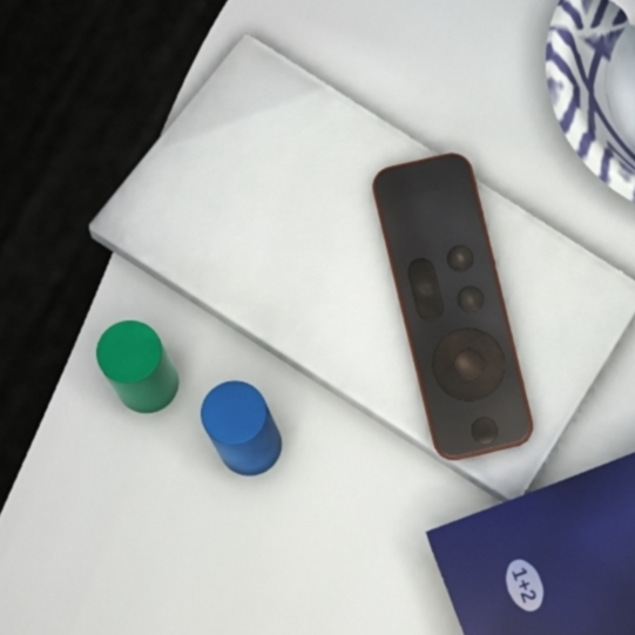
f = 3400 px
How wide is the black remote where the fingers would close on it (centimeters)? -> Around 4 cm, I'd say.
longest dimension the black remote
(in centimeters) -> About 14 cm.
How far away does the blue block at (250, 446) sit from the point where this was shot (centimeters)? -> Depth: 147 cm.
